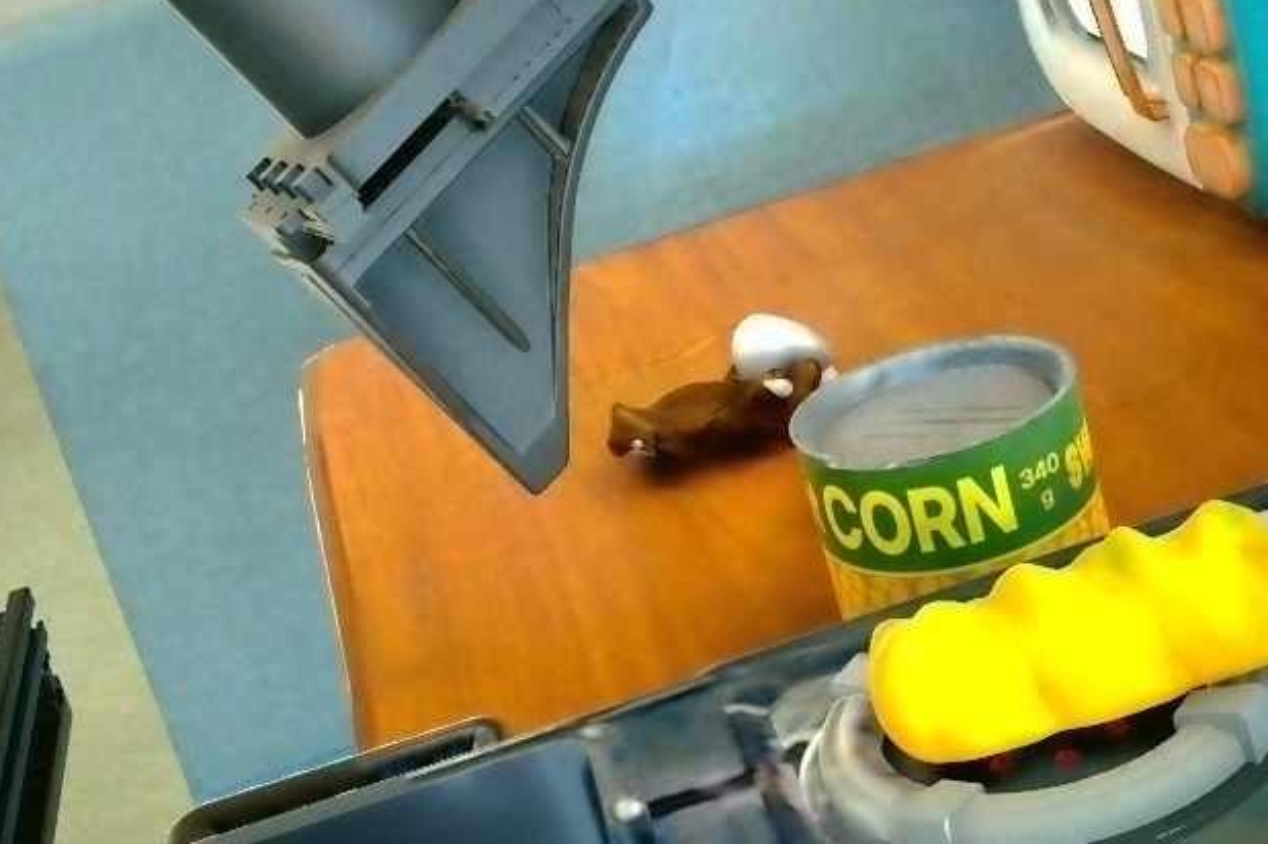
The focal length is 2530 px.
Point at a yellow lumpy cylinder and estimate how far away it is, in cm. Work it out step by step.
Location: (1207, 613)
Endpoints: (1059, 569), (1114, 719)
Span in the image = sqrt((1114 - 1059)^2 + (719 - 569)^2) = 160 px
Real span ≈ 2.8 cm
Distance = focal length * real span / span in the image = 2530 * 2.8 / 160 = 44.3 cm
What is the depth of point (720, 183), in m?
1.031
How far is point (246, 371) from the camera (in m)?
1.027
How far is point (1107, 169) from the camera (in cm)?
86.4
